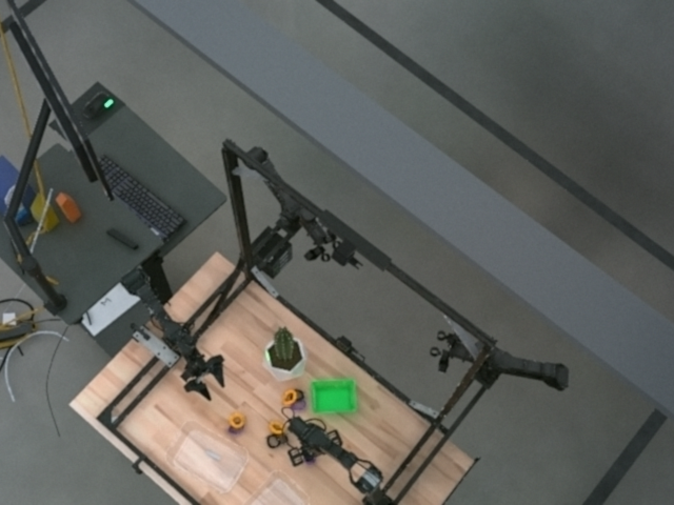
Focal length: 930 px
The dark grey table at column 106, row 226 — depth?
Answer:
Depth: 3.42 metres.
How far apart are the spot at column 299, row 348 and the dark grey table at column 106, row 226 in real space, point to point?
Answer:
0.85 metres or so.
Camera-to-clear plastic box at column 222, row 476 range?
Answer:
Around 3.24 metres.
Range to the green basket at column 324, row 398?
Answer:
It's roughly 3.35 metres from the lens.
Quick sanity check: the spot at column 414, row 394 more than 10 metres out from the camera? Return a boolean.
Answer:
False
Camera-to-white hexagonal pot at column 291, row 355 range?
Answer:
Somewhere near 3.23 metres.
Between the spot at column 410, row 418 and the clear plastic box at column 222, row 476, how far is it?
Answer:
My estimate is 0.69 metres.
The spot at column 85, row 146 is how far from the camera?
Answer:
I'd estimate 2.82 metres.
